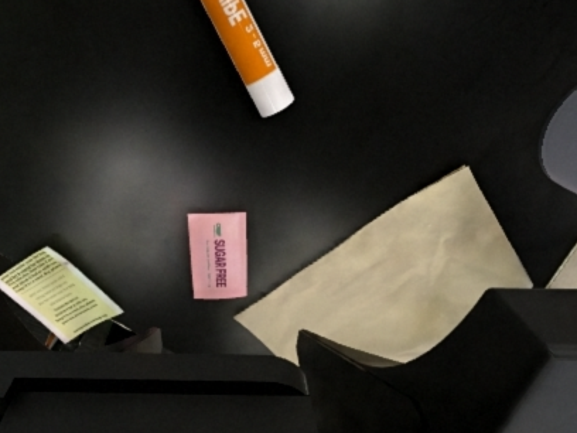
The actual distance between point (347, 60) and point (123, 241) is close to 16.0cm.
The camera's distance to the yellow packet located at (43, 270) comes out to 20.4cm.
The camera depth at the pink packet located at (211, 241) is 22.0cm.
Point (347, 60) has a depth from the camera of 19.4cm.
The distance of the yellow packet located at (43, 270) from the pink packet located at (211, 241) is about 10.4cm.
